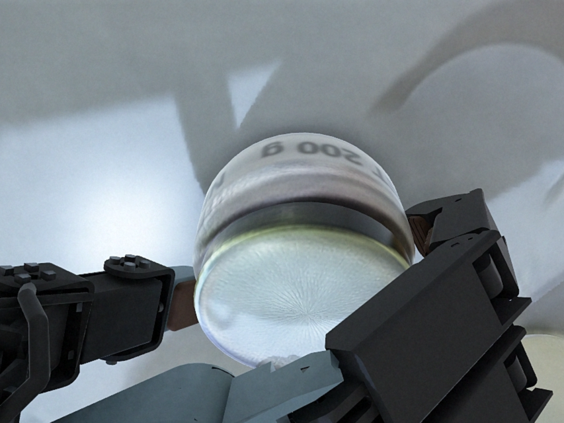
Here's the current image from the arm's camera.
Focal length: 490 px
Say the depth of pixel (264, 219). [inches] 5.6
depth of pixel (258, 221)
[inches] 5.6
Please verify whether the lens is less than 13 inches from pixel (289, 251). Yep
Pixel (508, 363) or pixel (209, 297), which one's closer? pixel (508, 363)
